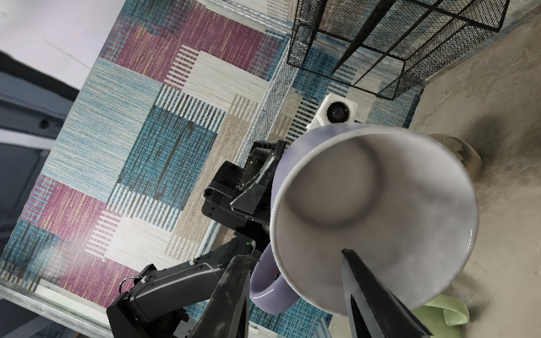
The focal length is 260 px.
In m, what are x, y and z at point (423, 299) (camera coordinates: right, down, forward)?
(0.067, 0.057, 0.115)

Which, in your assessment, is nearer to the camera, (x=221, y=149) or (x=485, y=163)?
(x=485, y=163)

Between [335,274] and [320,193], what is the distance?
6.1 centimetres

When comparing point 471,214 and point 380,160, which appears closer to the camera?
point 471,214

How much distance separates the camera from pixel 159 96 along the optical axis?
2.619 ft

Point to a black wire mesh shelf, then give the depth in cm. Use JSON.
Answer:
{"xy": [500, 24], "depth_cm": 36.7}

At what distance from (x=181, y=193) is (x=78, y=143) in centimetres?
34.3

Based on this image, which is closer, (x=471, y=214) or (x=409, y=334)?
(x=409, y=334)

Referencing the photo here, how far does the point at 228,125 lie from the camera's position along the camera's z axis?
797mm

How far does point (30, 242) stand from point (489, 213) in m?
1.09

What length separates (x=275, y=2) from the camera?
71.7 cm

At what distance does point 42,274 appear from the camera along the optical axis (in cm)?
76.8

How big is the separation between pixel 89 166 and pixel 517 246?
956 mm

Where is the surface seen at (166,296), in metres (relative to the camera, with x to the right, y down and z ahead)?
(-0.150, 0.183, 0.379)

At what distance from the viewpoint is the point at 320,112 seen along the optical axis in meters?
0.25

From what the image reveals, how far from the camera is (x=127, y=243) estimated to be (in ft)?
2.54

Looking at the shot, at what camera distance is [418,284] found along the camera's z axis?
123mm

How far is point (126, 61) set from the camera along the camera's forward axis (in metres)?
0.80
